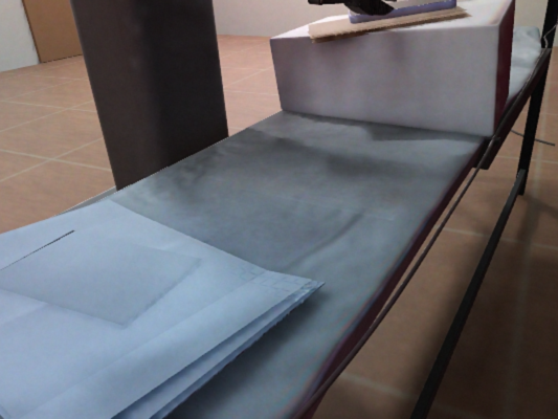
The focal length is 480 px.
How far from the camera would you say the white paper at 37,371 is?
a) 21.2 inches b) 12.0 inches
b
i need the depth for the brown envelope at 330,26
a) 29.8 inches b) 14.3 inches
a
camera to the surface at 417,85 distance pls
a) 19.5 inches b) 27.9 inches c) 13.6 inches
b
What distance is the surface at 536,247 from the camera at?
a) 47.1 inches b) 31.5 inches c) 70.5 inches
a
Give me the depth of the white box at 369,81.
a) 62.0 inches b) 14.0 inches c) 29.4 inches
c
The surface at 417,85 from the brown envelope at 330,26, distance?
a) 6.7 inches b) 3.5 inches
a
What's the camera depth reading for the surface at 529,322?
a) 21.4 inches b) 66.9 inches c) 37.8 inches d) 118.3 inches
c
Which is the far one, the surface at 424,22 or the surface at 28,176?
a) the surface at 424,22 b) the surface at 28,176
b
